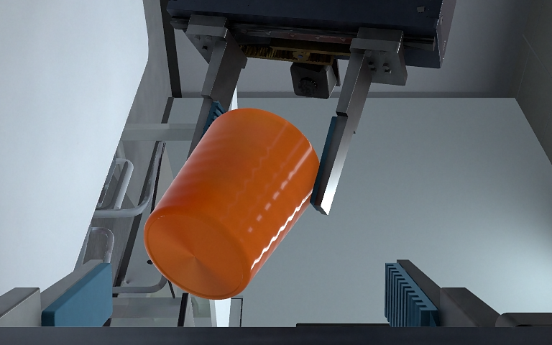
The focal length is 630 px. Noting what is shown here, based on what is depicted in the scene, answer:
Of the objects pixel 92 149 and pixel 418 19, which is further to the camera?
pixel 92 149

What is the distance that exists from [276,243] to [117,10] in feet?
2.399

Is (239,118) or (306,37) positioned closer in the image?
(239,118)

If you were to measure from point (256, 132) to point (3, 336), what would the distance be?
0.742 ft

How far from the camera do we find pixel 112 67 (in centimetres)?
90.5

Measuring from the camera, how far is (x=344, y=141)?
331 millimetres

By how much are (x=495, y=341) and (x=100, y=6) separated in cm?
84.6

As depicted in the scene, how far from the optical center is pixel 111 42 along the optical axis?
89.7cm

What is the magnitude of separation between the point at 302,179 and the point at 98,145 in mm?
587

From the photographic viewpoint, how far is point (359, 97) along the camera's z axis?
340 millimetres

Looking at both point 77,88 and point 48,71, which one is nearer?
point 48,71

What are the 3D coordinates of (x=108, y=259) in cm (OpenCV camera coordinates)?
(-49.8, 25.8, 187.3)

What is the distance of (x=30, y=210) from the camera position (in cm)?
61.3

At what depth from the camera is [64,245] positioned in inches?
27.86

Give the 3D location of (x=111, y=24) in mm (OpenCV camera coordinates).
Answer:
(-236, -212, 897)

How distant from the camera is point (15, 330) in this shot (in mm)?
87

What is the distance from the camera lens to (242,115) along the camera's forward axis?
31.7 centimetres
